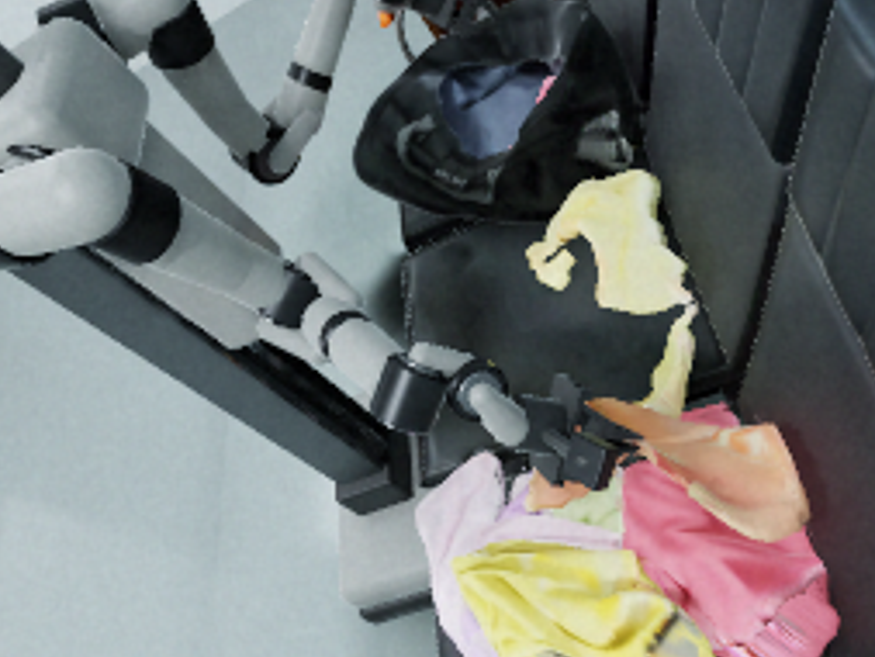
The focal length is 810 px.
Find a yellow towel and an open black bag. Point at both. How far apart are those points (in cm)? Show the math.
Yellow towel: at (565, 624), depth ≈ 89.7 cm
Open black bag: at (454, 102), depth ≈ 165.7 cm
Gap across the image ≈ 86.1 cm
Depth gap = 165.7 - 89.7 = 76.0 cm
Straight-line distance = √(gap across the image² + depth gap²) = √(86.1² + 76.0²) = 114.8 cm
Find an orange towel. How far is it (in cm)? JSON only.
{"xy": [766, 478], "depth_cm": 82.8}
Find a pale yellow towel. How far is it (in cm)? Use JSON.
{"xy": [617, 219], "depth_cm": 123.4}
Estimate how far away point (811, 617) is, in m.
0.84
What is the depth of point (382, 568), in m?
1.51
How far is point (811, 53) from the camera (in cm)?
70.7
